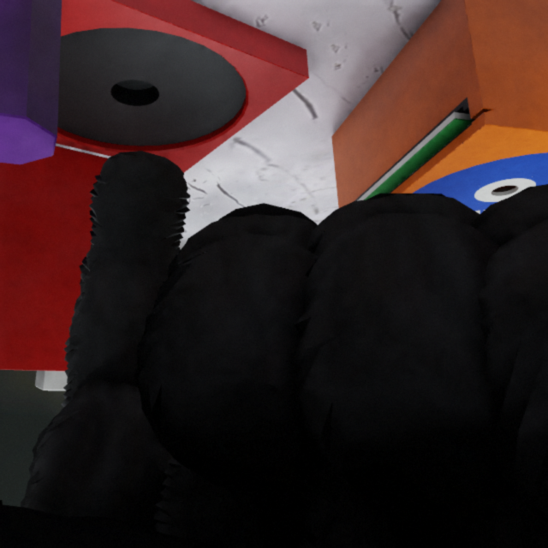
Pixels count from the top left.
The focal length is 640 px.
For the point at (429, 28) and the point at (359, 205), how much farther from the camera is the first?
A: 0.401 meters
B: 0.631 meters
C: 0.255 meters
C: 0.255 meters
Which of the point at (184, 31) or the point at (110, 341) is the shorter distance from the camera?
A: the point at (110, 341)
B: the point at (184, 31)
A: the point at (110, 341)
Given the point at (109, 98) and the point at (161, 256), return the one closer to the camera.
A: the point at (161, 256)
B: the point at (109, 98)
A: the point at (161, 256)
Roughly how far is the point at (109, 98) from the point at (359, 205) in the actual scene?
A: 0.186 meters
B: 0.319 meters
B: 0.319 meters
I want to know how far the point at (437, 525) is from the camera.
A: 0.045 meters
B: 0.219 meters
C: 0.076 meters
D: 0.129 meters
C: 0.076 meters
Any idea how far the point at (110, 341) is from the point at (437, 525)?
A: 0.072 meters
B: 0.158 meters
A: 0.072 meters
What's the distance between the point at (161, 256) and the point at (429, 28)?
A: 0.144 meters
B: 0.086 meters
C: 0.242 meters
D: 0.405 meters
C: 0.242 meters
